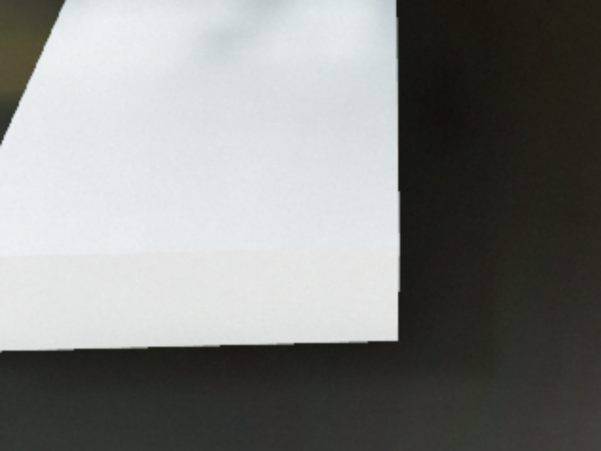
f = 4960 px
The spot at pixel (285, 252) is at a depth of 1.100 metres.
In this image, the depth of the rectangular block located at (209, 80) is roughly 1.138 metres.
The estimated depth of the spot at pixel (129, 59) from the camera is 1.143 metres.
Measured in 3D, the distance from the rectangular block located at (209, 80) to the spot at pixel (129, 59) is 0.020 metres.
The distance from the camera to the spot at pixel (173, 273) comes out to 1.103 metres.
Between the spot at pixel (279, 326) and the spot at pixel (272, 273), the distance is 0.017 metres.
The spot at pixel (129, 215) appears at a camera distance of 1.107 metres.
